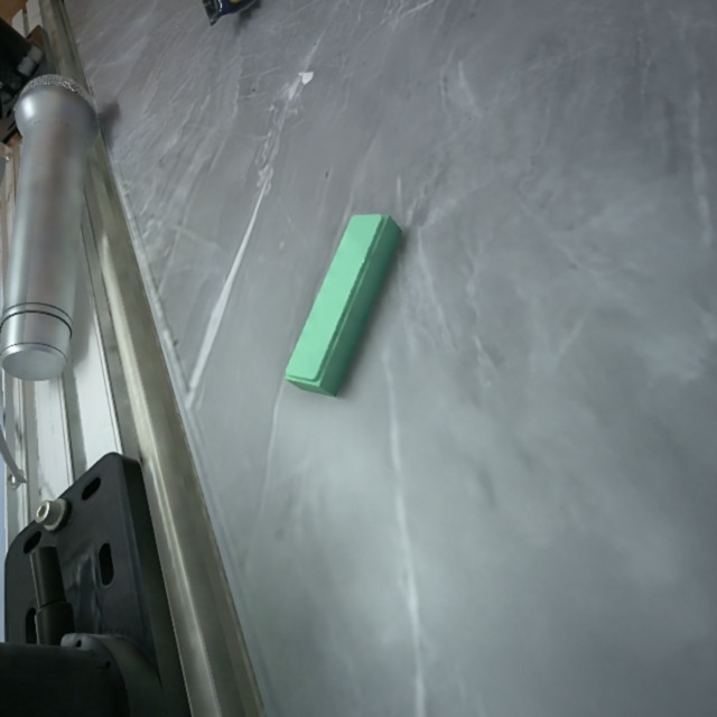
How far off is the green rectangular block at column 357, row 263 from whoever took this picture? (Unit: mm) Return JSON.
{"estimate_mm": 193}
Could you figure out which of the surface at column 530, row 421 and the silver microphone at column 37, row 331 is farther away? Return JSON.
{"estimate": "silver microphone at column 37, row 331"}
Find the distance between the surface at column 366, row 394 and the camera. (Unit: mm) Return JSON.
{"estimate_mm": 183}
